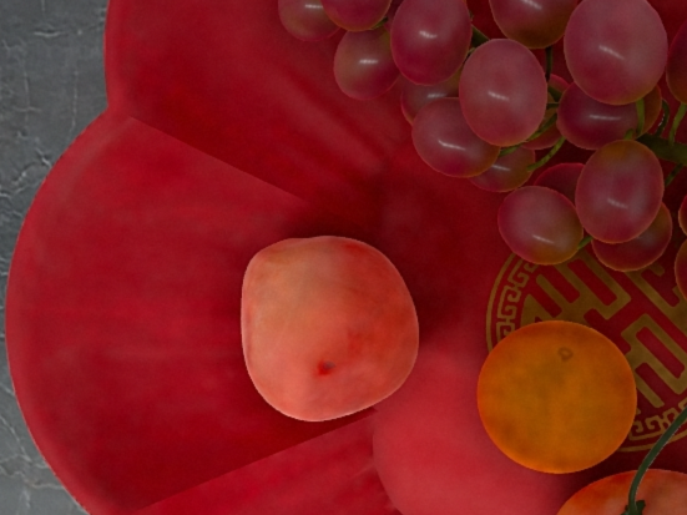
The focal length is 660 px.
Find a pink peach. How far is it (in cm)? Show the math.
Pixel: (343, 343)
Edges: (322, 235), (337, 417)
Size in pixels = √((337 - 322)² + (417 - 235)²) = 183 px
Actual size ≈ 4.0 cm
Depth = focal length × actual size / size in pixels = 660 × 4.0 / 183 = 14.4 cm
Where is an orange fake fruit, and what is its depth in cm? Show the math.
Pixel: (534, 402)
Edges: (477, 397), (637, 397)
Size in pixels = 637 - 477 = 160 px
Actual size ≈ 3.2 cm
Depth = focal length × actual size / size in pixels = 660 × 3.2 / 160 = 13.2 cm
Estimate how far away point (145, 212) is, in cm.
15.2
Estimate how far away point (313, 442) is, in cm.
16.6
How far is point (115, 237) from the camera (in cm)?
15.0
